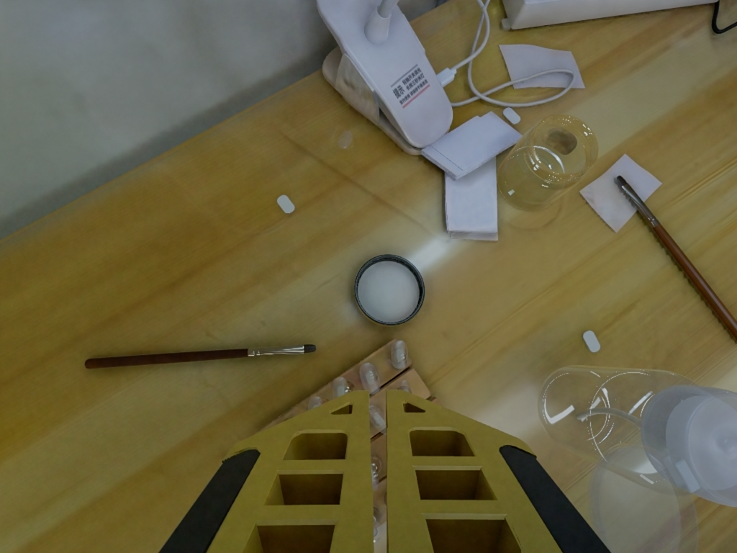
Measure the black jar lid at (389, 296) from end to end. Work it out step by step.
Physical size ≈ 5.1 cm
Edge pixels: (389, 254), (389, 326)
Size in the image = 326 - 254 = 72 px
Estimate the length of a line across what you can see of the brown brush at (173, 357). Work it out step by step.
Physical size ≈ 15.2 cm
Edge pixels: (84, 364), (315, 347)
Size in the image = √((315 - 84)² + (364 - 347)²) = 232 px
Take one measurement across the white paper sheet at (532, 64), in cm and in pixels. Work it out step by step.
Physical size ≈ 6.2 cm
Edge pixels: (504, 61), (578, 69)
Size in the image = √((578 - 504)² + (69 - 61)²) = 74 px
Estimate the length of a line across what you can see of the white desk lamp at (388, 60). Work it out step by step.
Physical size ≈ 6.8 cm
Edge pixels: (344, 99), (417, 37)
Size in the image = √((417 - 344)² + (99 - 37)²) = 96 px
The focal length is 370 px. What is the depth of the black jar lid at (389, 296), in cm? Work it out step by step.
Distance from the camera = focal length × physical size / size in the image = 370 × 5.1 / 72 = 26.2 cm
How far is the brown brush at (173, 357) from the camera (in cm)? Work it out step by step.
Distance from the camera = focal length × physical size / size in the image = 370 × 15.2 / 232 = 24.2 cm
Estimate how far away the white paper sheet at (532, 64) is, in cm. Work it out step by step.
Distance from the camera = focal length × physical size / size in the image = 370 × 6.2 / 74 = 31.0 cm
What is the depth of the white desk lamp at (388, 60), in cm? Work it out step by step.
Distance from the camera = focal length × physical size / size in the image = 370 × 6.8 / 96 = 26.2 cm
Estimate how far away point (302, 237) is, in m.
0.28
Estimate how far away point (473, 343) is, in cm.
26.6
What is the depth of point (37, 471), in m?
0.24
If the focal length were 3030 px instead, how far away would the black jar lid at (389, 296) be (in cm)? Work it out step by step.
Distance from the camera = focal length × physical size / size in the image = 3030 × 5.1 / 72 = 214.6 cm
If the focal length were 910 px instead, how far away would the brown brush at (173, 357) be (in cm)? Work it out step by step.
Distance from the camera = focal length × physical size / size in the image = 910 × 15.2 / 232 = 59.6 cm
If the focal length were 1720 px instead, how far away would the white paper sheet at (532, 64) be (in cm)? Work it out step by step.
Distance from the camera = focal length × physical size / size in the image = 1720 × 6.2 / 74 = 144.1 cm
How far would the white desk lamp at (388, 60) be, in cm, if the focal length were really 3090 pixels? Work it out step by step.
Distance from the camera = focal length × physical size / size in the image = 3090 × 6.8 / 96 = 218.9 cm
